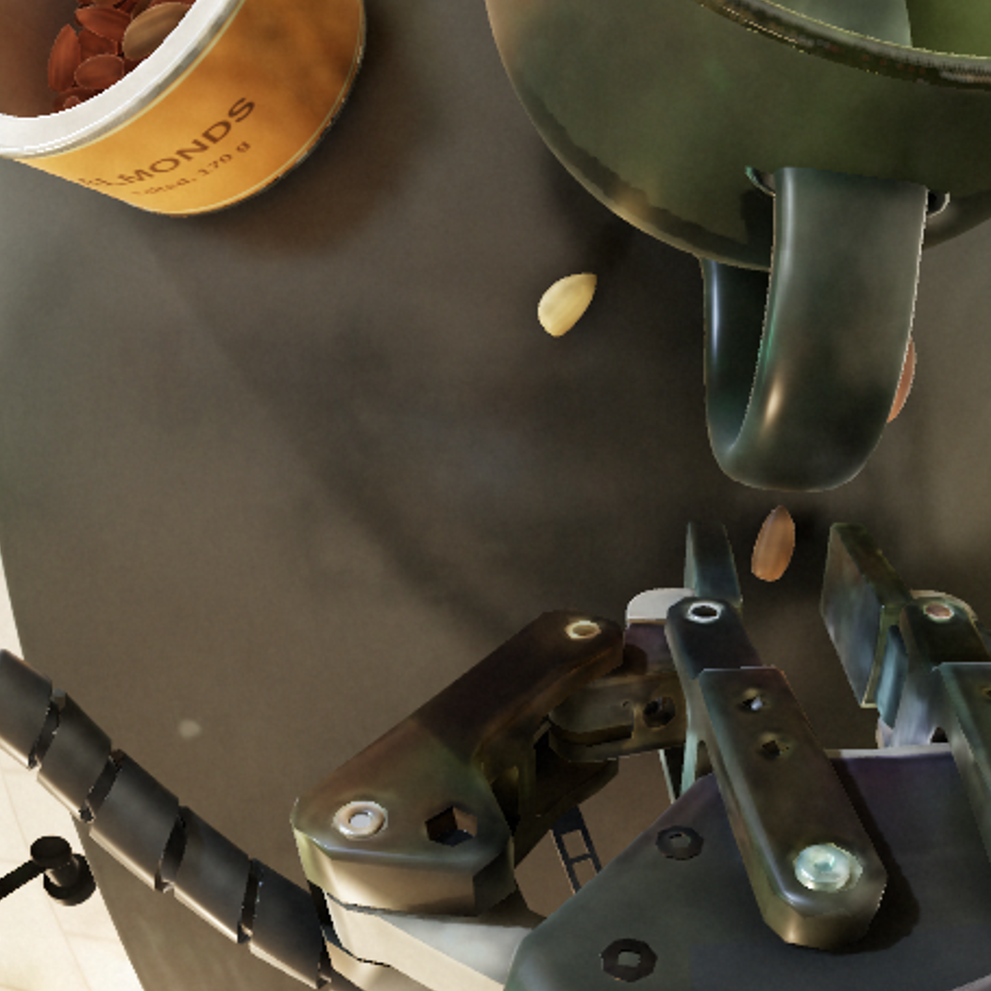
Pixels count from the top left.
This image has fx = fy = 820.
Query: on the wrist cam picture how far up or down is the spot at (523, 138) from where the fingers aim
Tell me briefly.
Result: Jog 3.5 inches up.
Query: What's the distance between the gripper's fingertips and the spot at (173, 604)? Tell me briefly.
Result: My estimate: 5.7 inches.
Query: how far sideways is the spot at (523, 138) from the tool tip
Tell me briefly.
Result: It's 2.1 inches left.
Query: With 2.6 inches more along my pointing direction, would I still be short of the spot at (523, 138)? True or false?
Result: false
